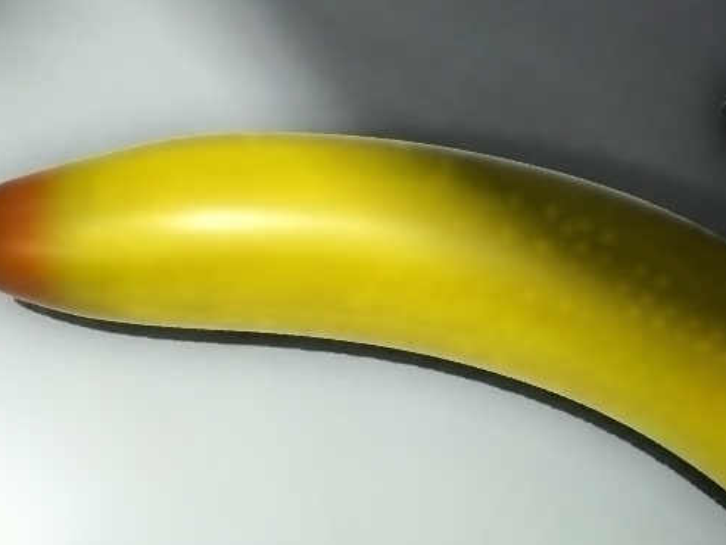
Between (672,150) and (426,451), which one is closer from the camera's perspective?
(426,451)

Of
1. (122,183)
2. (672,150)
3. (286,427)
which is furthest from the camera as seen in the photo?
(672,150)

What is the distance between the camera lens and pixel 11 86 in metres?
0.183

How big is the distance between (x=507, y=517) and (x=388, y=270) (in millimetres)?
54

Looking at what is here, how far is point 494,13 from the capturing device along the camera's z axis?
0.205 m

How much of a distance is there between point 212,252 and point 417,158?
3.5cm

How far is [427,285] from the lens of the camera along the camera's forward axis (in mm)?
154

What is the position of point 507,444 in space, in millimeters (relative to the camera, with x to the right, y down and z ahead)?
(26, 31, 182)

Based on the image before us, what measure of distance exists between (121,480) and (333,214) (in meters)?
0.059

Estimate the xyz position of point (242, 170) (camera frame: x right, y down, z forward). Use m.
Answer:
(-0.018, -0.016, 0.154)

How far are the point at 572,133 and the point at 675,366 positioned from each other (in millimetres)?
62

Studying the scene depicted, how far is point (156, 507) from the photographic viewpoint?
168mm

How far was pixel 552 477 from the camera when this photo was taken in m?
0.182

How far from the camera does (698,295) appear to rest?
15.7 cm

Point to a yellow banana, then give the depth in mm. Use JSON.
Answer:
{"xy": [335, 262], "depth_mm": 153}

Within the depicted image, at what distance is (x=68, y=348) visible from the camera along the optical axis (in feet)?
0.566

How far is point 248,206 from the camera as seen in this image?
15.2cm

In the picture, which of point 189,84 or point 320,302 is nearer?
point 320,302
